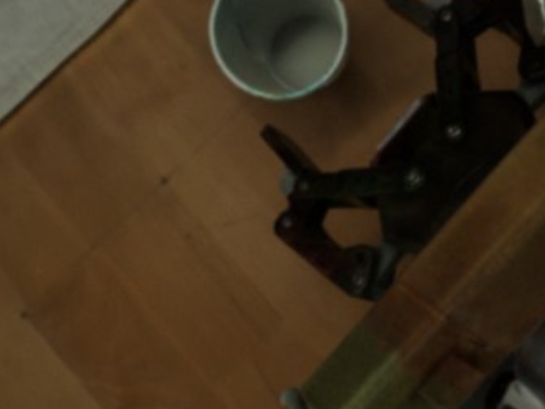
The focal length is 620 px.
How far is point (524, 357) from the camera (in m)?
0.214
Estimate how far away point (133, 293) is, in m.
0.456
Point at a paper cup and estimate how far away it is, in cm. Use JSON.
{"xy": [255, 12], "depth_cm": 37.4}
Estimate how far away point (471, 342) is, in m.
0.169
